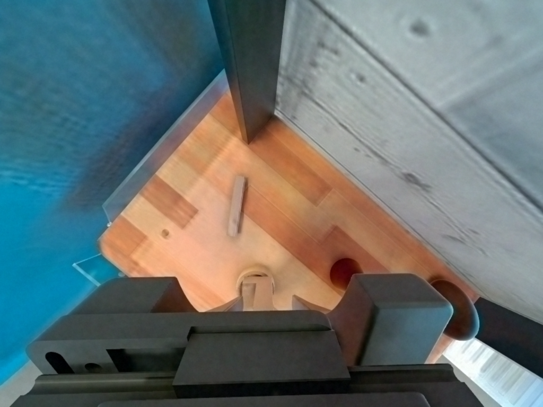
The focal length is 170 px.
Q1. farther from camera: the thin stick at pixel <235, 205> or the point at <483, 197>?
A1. thin stick at pixel <235, 205>

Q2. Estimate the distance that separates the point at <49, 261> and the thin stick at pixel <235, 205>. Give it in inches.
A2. 11.8

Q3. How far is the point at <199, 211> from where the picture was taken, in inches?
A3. 7.7

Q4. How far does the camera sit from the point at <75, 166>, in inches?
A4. 7.4

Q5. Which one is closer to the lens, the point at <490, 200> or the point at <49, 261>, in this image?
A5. point at <490, 200>

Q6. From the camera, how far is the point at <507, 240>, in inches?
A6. 4.3

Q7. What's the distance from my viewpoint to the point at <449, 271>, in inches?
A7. 8.1

